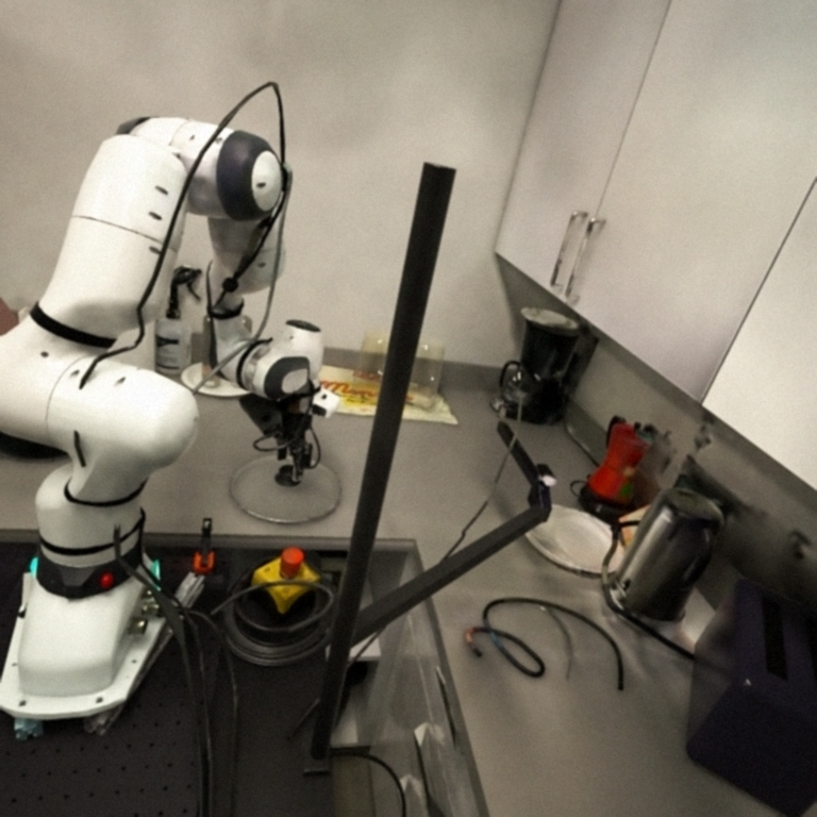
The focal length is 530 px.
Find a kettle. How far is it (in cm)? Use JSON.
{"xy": [659, 546], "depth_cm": 100.4}
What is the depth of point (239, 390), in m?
1.573
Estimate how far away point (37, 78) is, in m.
1.285
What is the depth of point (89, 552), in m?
0.635
